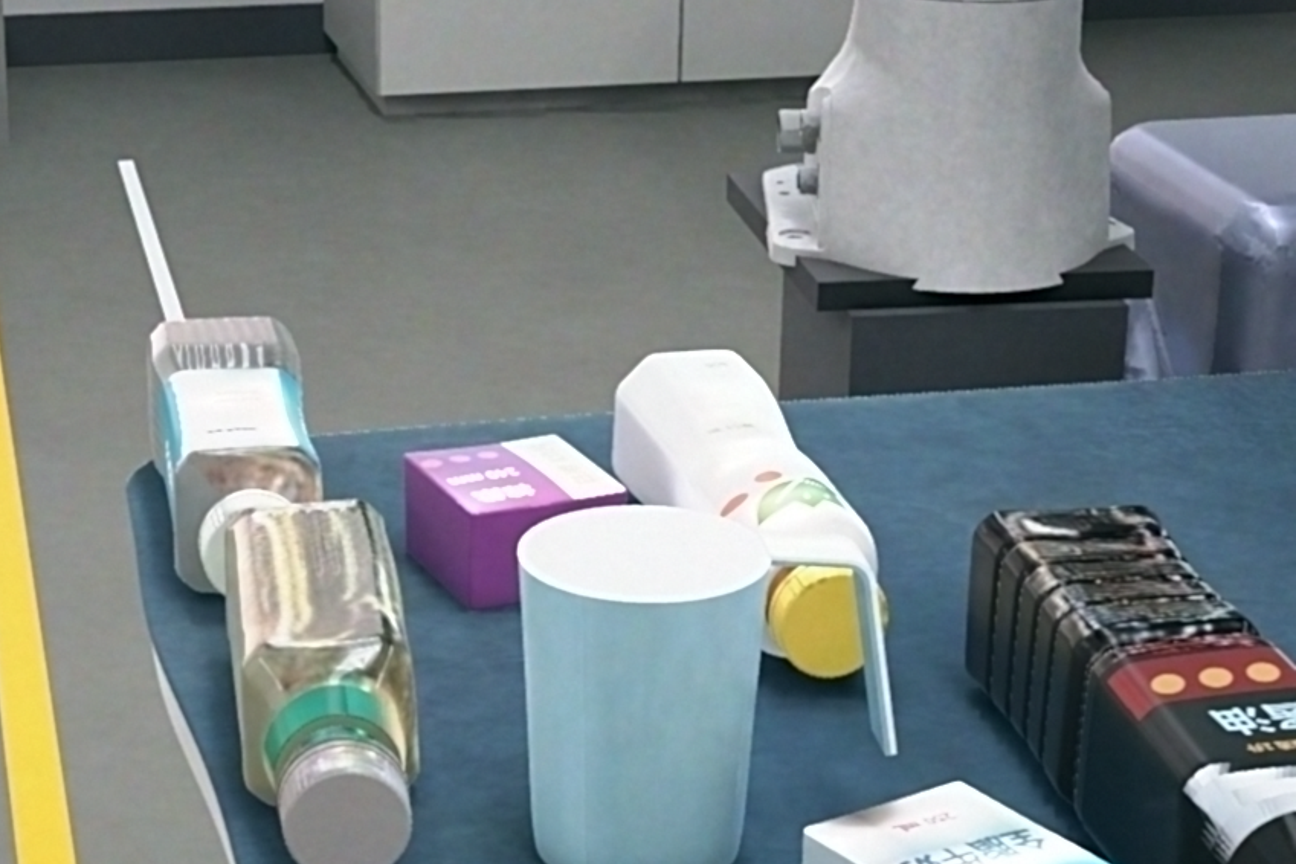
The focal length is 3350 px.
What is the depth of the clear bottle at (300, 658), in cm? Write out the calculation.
Physical size ≈ 6.1 cm
Edge pixels: (233, 666), (408, 646)
Apparent size = sqrt((408 - 233)^2 + (666 - 646)^2) = 176 px
Depth = focal length * physical size / apparent size = 3350 * 6.1 / 176 = 116.1 cm
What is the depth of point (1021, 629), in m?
1.137
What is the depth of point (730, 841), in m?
1.059
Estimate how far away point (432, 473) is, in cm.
128.5
